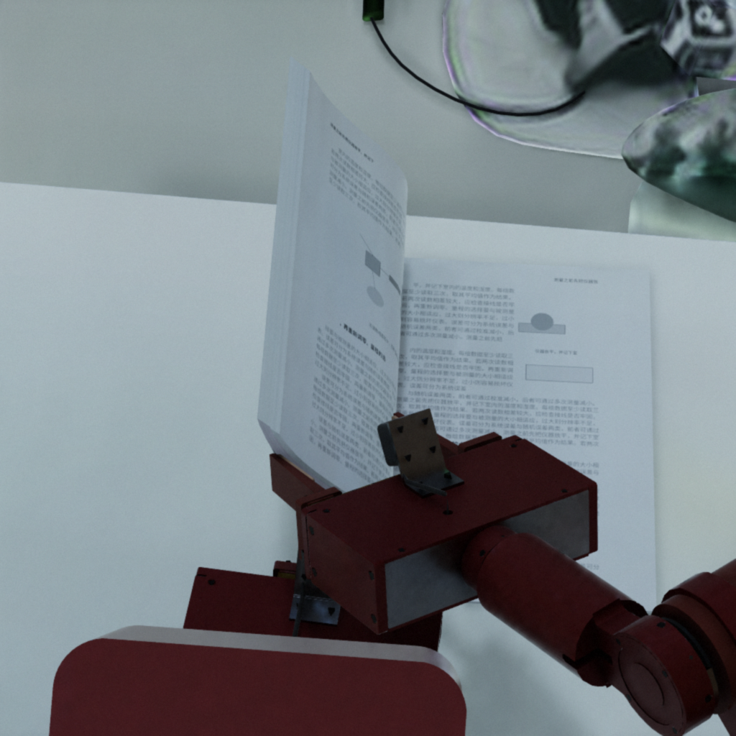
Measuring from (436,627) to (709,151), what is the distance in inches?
46.73

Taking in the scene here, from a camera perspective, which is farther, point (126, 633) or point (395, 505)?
point (395, 505)

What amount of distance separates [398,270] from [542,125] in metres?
1.213

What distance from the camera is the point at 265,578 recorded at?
1.314 metres

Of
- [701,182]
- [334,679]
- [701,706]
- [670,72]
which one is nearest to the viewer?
[334,679]

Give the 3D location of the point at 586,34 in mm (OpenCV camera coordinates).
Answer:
(251, -383, 2665)

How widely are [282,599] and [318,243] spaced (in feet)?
0.740

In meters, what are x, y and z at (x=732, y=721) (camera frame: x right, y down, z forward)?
(0.177, 0.171, 1.124)

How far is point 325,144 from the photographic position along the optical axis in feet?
4.712

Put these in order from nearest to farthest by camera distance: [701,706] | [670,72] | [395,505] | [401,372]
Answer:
1. [701,706]
2. [395,505]
3. [401,372]
4. [670,72]

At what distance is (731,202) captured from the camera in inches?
94.07

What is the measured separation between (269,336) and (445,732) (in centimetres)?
72.5

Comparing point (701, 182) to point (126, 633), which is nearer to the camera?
point (126, 633)

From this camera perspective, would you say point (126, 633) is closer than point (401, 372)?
Yes

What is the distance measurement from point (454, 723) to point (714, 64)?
2.093 metres

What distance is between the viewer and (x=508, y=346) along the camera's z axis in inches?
61.06

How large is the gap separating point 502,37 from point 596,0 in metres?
0.120

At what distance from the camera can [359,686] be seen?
60.1cm

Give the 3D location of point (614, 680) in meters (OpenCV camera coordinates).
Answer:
(0.120, 0.152, 1.130)

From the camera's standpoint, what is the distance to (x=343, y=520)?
121.5 centimetres

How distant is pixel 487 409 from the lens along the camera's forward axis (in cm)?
152.3

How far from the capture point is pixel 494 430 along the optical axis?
151.4 centimetres

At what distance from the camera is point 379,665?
0.601 meters
